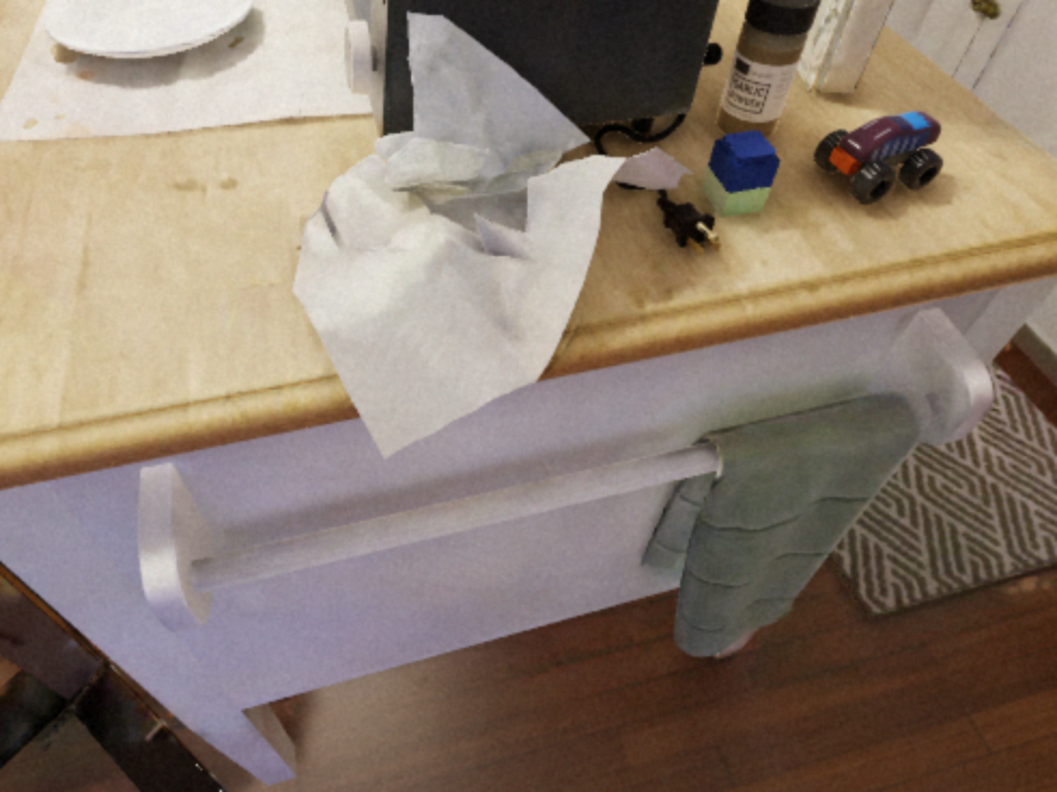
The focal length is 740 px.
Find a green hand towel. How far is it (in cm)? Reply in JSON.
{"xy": [745, 562], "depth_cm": 59.1}
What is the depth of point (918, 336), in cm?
53.4
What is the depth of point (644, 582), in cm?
81.8
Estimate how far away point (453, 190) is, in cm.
43.7
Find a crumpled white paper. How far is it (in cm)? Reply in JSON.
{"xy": [470, 199], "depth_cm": 48.4}
